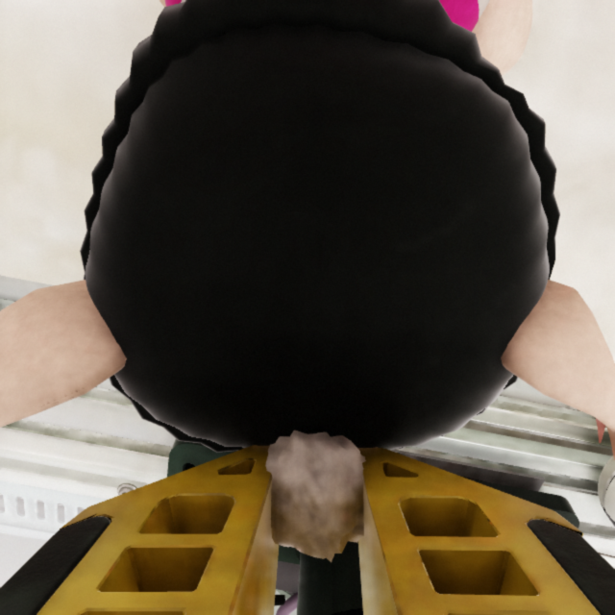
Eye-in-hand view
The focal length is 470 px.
camera-to-spot at (264, 405) distance	7.8 cm
d_depth(the spot at (584, 188), the spot at (96, 233))	9.4 cm
the spot at (180, 426) depth value	9.2 cm
